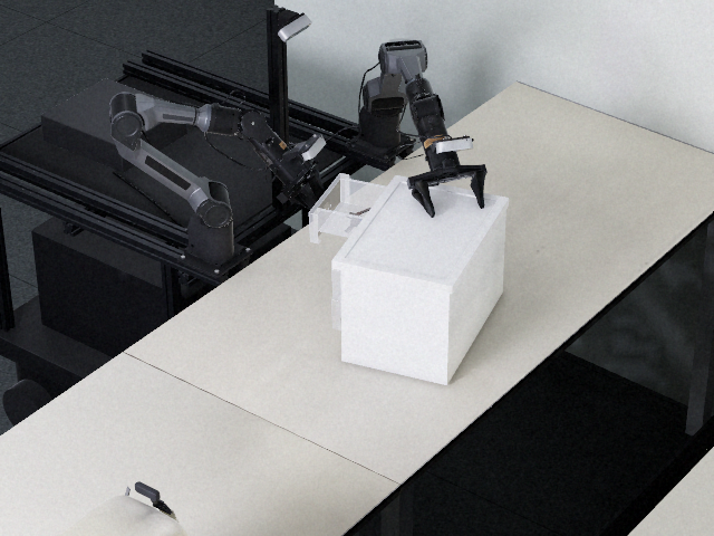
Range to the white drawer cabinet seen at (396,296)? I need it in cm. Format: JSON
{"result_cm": 381}
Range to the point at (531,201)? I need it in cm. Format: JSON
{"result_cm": 445}
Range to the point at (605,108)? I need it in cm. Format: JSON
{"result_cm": 478}
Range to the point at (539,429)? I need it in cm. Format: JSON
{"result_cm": 497}
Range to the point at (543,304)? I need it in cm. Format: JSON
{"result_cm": 411}
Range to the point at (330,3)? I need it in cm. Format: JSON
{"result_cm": 524}
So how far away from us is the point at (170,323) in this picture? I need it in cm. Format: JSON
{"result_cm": 406}
